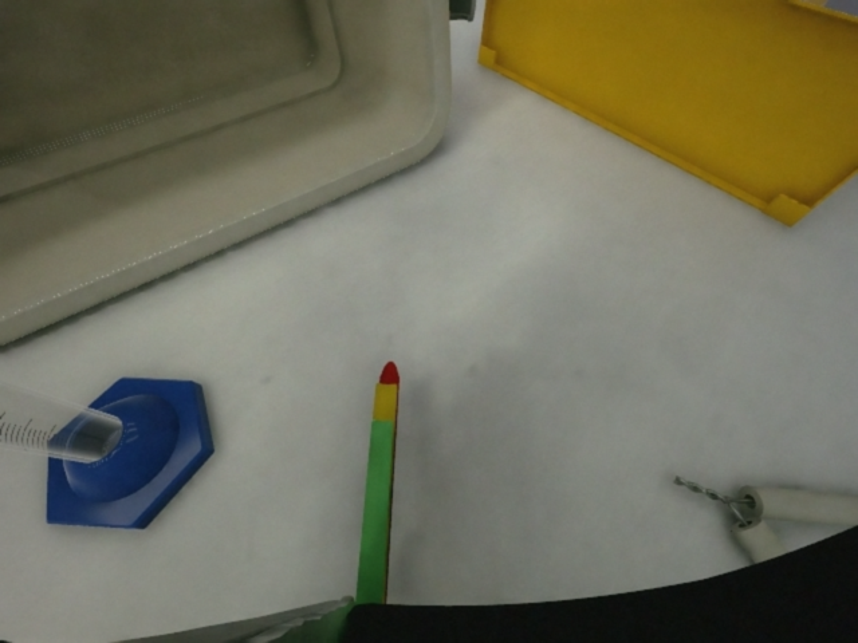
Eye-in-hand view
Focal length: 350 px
what is distance of the clay triangle to the camera
Roughly is fine. Tell me briefly.
0.11 m from the camera.
Side offset from my fingertips to the clear graduated cylinder? Roughly is fine. Tell me briefly.
0.09 m to the left.
what's the forward distance to the green spoon seen at (377, 456) from the fingertips along the gripper's pointing direction
Roughly is fine. Tell me briefly.
0.02 m ahead.
What's the horizontal offset of the clay triangle from the tool tip in this view? Roughly is fine. Tell me briefly.
Maybe 0.12 m to the right.
For the fingertips to meet the yellow spoon seen at (388, 405), what sideways, vertical and forward/back shift is required? Roughly is fine. Answer in a sentence.
0.00 m to the right, 0.04 m up and 0.03 m forward to get there.
How far must I push the gripper forward so the fingertips line up with the clear graduated cylinder? Roughly is fine. Tell me briefly.
0.03 m forward.
